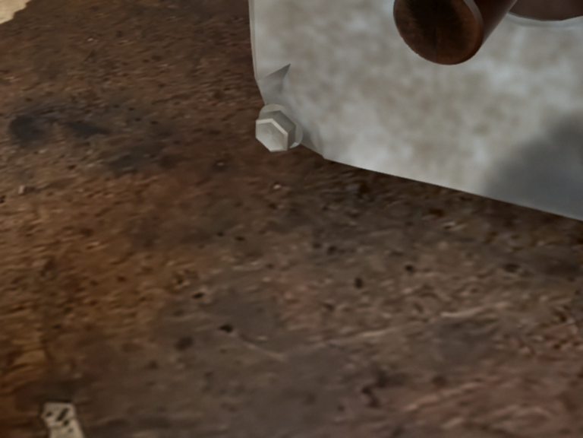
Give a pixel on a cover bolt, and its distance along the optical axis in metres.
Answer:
(275, 137), 0.314 metres

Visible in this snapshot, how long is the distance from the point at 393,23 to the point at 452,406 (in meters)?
0.100

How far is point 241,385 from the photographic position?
271mm

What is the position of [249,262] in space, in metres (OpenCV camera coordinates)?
(-0.012, 0.013, 0.308)

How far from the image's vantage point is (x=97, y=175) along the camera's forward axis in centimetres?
35.0

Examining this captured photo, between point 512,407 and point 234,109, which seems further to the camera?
point 234,109

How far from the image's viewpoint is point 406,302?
0.948 feet

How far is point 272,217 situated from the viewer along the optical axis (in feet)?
1.062

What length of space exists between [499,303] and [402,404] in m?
0.044

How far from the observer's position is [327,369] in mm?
272

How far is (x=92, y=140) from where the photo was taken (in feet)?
1.204

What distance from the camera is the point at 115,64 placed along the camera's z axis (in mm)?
407

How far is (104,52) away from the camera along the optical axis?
41.5 centimetres

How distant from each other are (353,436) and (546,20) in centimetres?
11.2

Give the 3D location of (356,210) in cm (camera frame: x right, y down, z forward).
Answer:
(2.0, -0.3, 32.3)

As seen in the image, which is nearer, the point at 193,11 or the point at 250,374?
the point at 250,374

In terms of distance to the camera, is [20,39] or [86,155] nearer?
[86,155]

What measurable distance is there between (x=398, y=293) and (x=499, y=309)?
2.8 centimetres
